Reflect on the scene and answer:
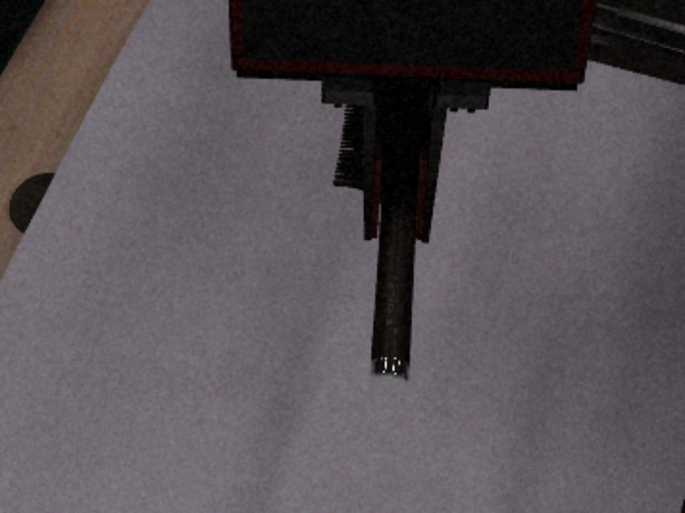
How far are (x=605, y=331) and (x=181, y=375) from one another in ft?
0.974

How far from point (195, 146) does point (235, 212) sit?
0.066 m

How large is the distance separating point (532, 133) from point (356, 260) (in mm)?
170

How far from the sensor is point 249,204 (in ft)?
2.336

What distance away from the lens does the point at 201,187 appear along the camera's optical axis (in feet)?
2.359

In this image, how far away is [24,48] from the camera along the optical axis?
808 millimetres

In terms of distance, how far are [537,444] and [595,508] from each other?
0.055 m

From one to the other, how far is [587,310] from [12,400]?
0.406 m

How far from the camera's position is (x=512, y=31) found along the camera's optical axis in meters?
0.427

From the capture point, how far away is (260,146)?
734 millimetres

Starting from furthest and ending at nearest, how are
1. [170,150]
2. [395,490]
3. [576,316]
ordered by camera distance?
1. [170,150]
2. [576,316]
3. [395,490]

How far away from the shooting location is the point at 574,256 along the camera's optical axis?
0.687 m

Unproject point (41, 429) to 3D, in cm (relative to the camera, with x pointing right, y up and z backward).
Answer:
(-20.6, -11.8, -64.0)

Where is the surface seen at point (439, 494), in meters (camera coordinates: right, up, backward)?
(0.064, -0.157, -0.615)

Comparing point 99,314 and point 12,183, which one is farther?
point 12,183

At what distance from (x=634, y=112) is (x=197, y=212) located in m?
0.341

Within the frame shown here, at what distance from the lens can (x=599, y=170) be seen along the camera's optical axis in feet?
2.352

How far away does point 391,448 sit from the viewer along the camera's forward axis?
629mm

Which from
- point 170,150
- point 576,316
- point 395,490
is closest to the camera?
point 395,490

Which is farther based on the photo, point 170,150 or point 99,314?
point 170,150

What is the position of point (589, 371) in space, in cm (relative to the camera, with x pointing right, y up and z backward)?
(17.0, -8.0, -64.9)

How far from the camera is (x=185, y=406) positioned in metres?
0.645

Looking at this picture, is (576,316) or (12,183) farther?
(12,183)
